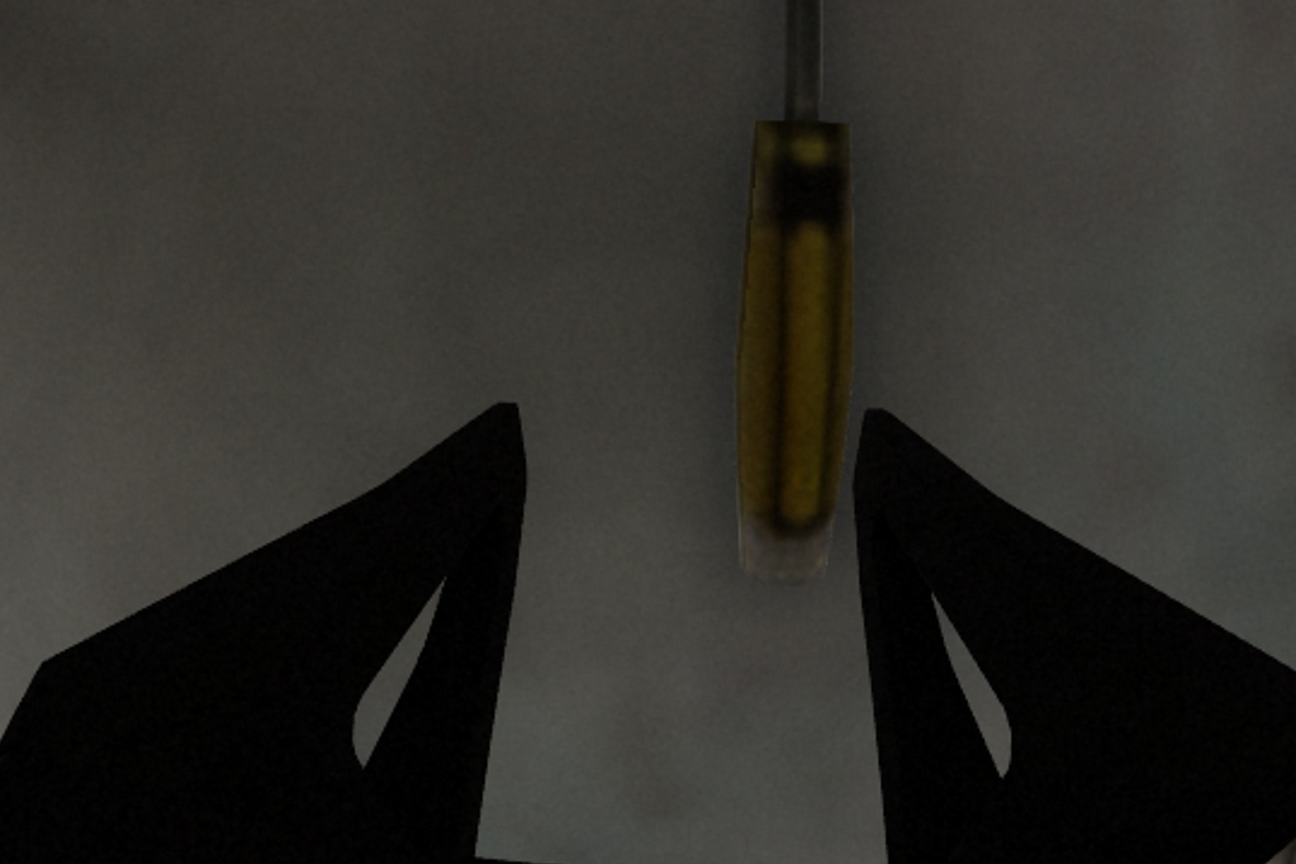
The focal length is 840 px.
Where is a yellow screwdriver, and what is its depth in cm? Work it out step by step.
Pixel: (797, 271)
Edge pixels: (753, 130), (849, 130)
Apparent size = 849 - 753 = 96 px
Real size ≈ 1.6 cm
Distance from the camera = focal length · real size / apparent size = 840 · 1.6 / 96 = 14.0 cm
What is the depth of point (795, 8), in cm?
12.9
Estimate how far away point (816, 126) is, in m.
0.131
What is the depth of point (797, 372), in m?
0.139
